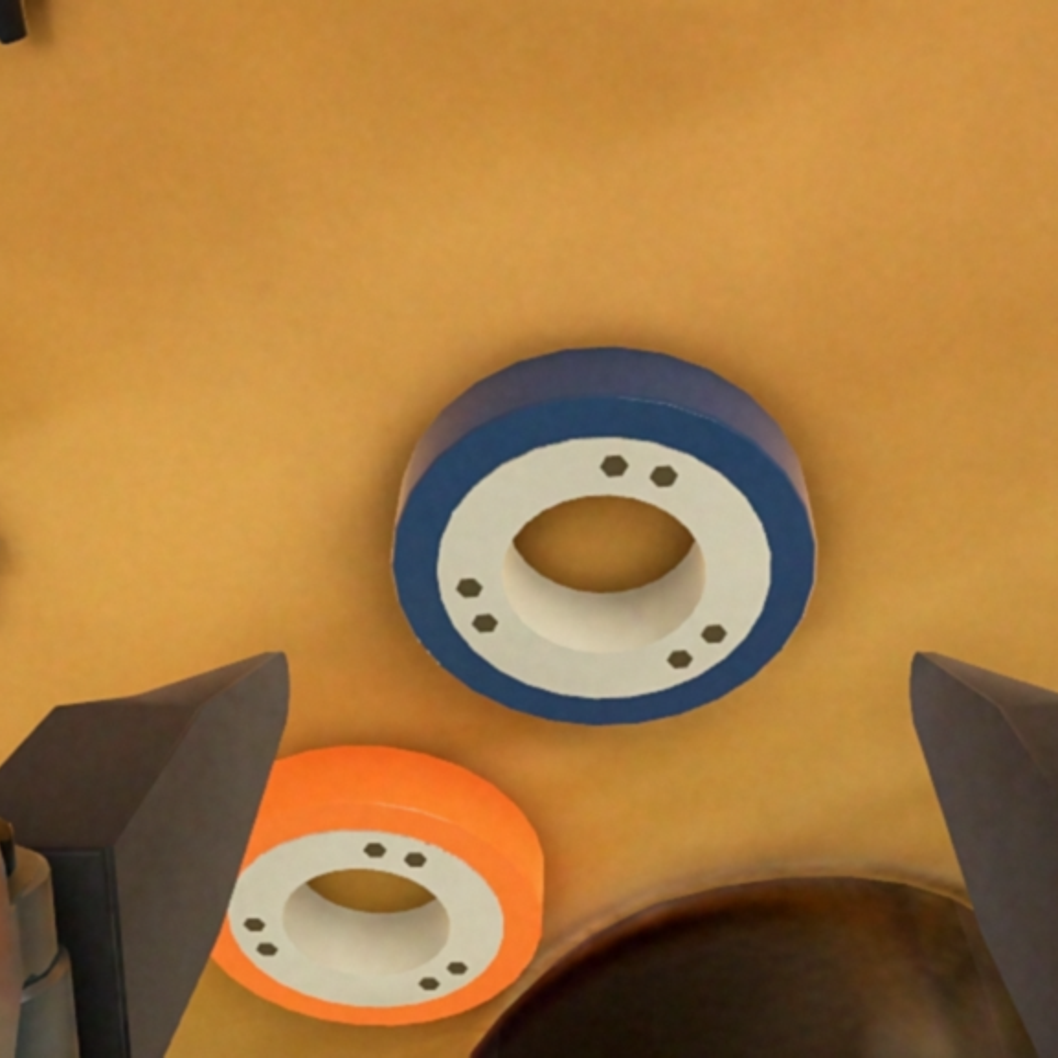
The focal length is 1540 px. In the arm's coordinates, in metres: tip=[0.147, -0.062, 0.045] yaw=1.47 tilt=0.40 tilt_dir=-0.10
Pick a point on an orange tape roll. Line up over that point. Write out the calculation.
Orange tape roll: at (368, 814)
Spot straight below the gripper: (598, 459)
Gap right in the image ≈ -0.033 m
Gap up in the image ≈ -0.053 m
Image right, in the arm's axes = (cos(yaw), sin(yaw)) = (cos(1.47), sin(1.47)) = (0.101, 0.995)
Image up, in the arm's axes = (-sin(yaw), cos(yaw)) = (-0.995, 0.101)
Move = gap right · image right + gap up · image up = -0.033 · (0.101, 0.995) + (-0.053) · (-0.995, 0.101) = (0.049, -0.038) m
Target = tip + move = (0.147, -0.062) + (0.049, -0.038) = (0.196, -0.100) m
Length of the move = √(0.049² + (-0.038)²) = 0.062 m
Lined up to begin with (within 0.02 m)? 0.062 ≥ 0.02, so no
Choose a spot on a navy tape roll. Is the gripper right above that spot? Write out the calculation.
Navy tape roll: at (744, 616)
Spot straight below the gripper: (598, 459)
Gap right in the image ≈ 0.018 m
Gap up in the image ≈ -0.015 m
Image right, in the arm's axes = (cos(yaw), sin(yaw)) = (cos(1.47), sin(1.47)) = (0.101, 0.995)
Image up, in the arm's axes = (-sin(yaw), cos(yaw)) = (-0.995, 0.101)
Move = gap right · image right + gap up · image up = 0.018 · (0.101, 0.995) + (-0.015) · (-0.995, 0.101) = (0.017, 0.016) m
Target = tip + move = (0.147, -0.062) + (0.017, 0.016) = (0.164, -0.046) m
Length of the move = √(0.017² + 0.016²) = 0.023 m
Lined up (within 0.02 m)? 0.023 ≥ 0.02, so no
